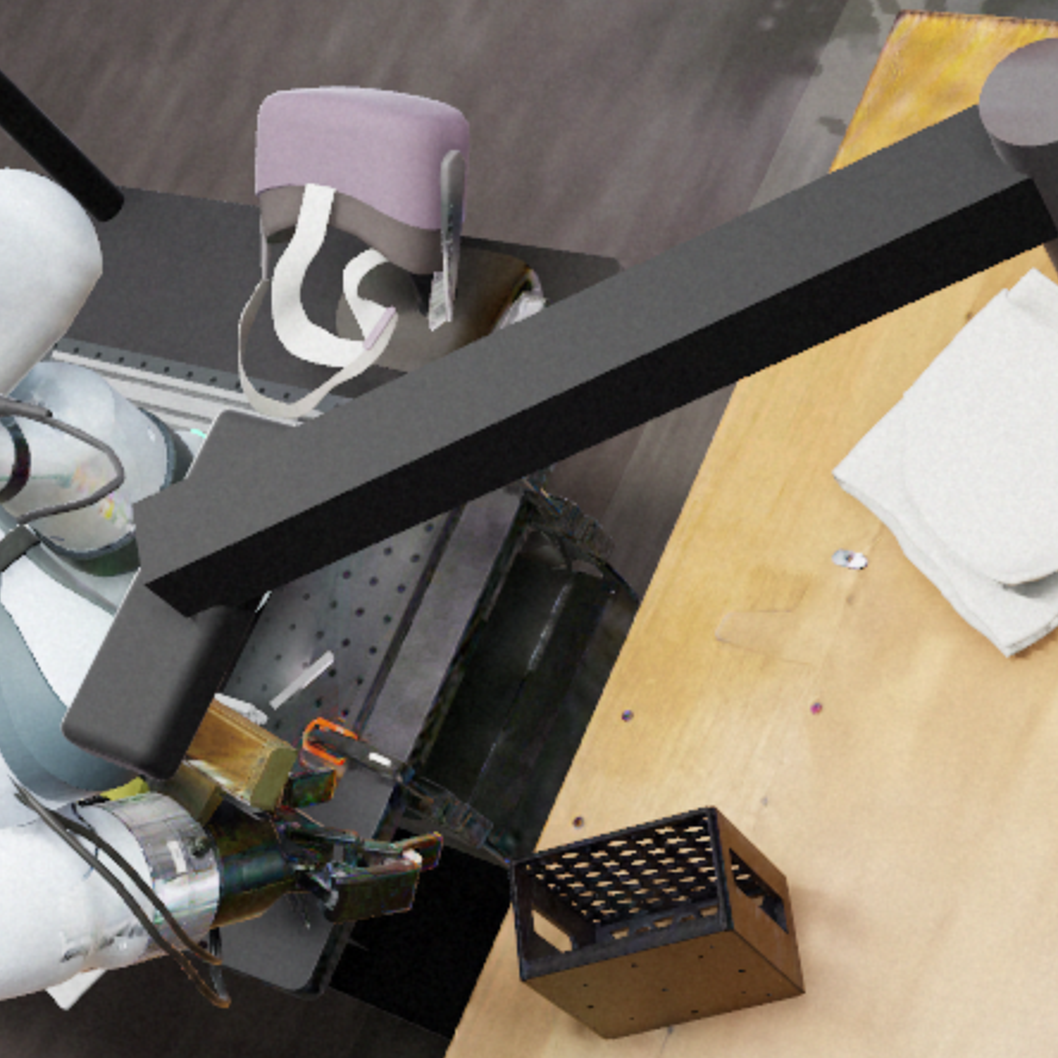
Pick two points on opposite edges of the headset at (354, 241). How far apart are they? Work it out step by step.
Real size ≈ 20.6 cm
Opposite edges: (342, 380), (368, 88)
Size in pixels = √((368 - 342)² + (380 - 88)²) = 293 px
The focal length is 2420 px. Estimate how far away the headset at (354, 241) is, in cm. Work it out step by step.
Depth = focal length × real size / size in pixels = 2420 × 20.6 / 293 = 170.1 cm
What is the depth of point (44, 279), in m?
1.501
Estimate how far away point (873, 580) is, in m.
1.573
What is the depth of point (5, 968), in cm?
120.1
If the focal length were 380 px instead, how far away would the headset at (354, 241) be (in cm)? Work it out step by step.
Depth = focal length × real size / size in pixels = 380 × 20.6 / 293 = 26.7 cm
